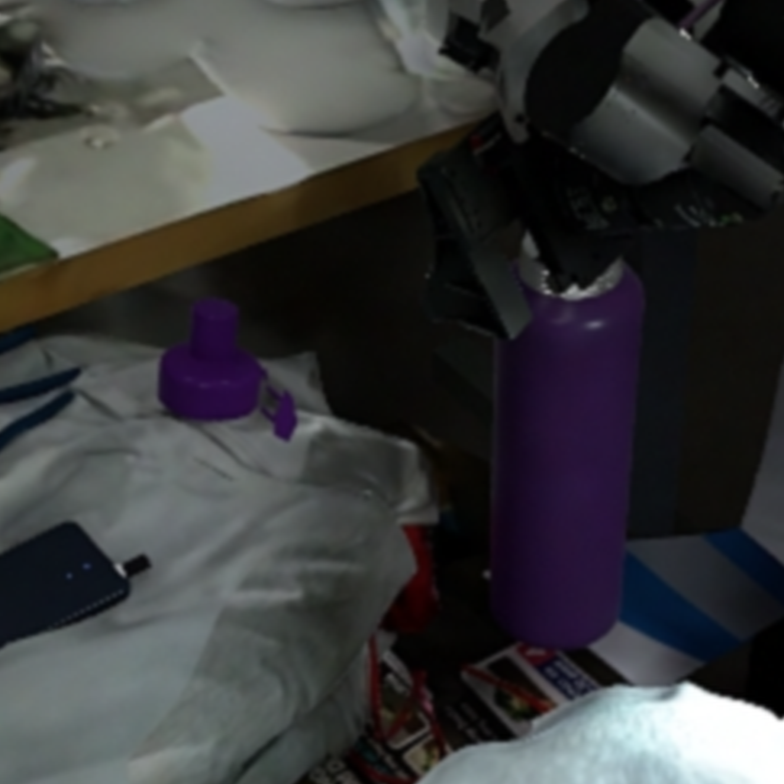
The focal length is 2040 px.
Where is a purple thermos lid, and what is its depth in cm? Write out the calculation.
Pixel: (237, 375)
Edge pixels: (212, 300), (212, 422)
Apparent size = 422 − 300 = 122 px
True size ≈ 7.9 cm
Distance = focal length × true size / apparent size = 2040 × 7.9 / 122 = 132.1 cm
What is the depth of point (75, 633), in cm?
118.9
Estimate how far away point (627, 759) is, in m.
0.884
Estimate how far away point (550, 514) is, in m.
1.289
